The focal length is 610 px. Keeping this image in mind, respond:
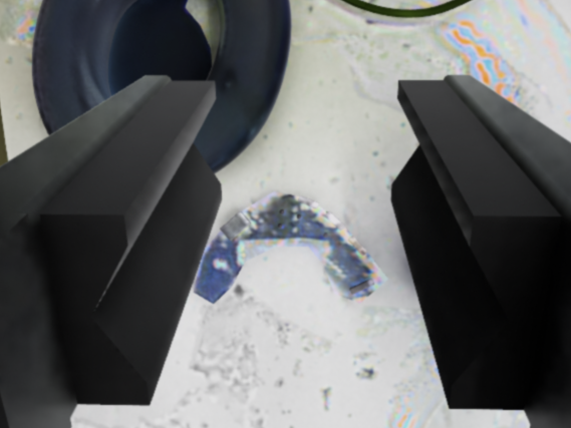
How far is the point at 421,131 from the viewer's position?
7.9 cm

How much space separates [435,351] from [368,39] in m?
0.163

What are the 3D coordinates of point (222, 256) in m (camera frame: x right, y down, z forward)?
(-0.022, 0.015, 0.219)

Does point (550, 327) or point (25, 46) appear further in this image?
point (25, 46)

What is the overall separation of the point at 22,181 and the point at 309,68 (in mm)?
167

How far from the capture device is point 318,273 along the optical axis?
8.61 inches

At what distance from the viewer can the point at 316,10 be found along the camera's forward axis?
0.214 m

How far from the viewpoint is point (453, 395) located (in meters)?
0.061

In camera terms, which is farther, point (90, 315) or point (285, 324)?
point (285, 324)

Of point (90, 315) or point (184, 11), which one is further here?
point (184, 11)

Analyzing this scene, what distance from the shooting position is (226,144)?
20.1 cm

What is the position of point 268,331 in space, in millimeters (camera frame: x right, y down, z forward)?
(-6, 42, 221)

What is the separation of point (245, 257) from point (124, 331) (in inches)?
6.12

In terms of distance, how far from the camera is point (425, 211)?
0.290ft

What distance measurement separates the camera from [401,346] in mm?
218

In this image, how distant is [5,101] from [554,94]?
0.194 meters

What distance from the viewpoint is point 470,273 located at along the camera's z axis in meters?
0.068
